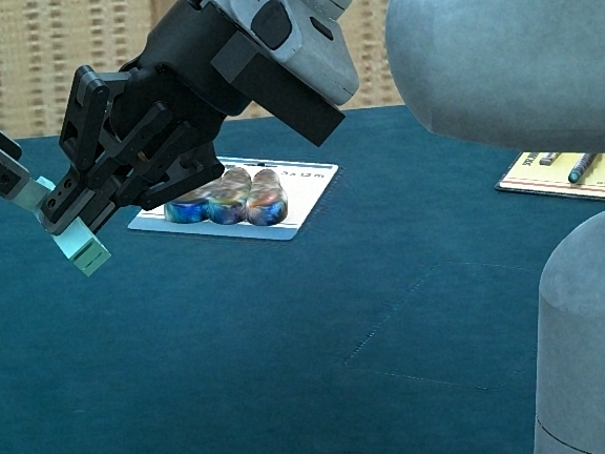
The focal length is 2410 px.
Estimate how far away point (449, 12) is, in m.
1.07
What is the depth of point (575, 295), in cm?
112.1
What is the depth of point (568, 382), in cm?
113.4
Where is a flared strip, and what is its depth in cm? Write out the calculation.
Position in the image: (85, 254)
Endpoints: (66, 228), (98, 266)
Apparent size = √((98 - 66)² + (266 - 228)²) = 50 px
True size ≈ 3.1 cm
Depth = focal length × true size / apparent size = 2410 × 3.1 / 50 = 149.4 cm
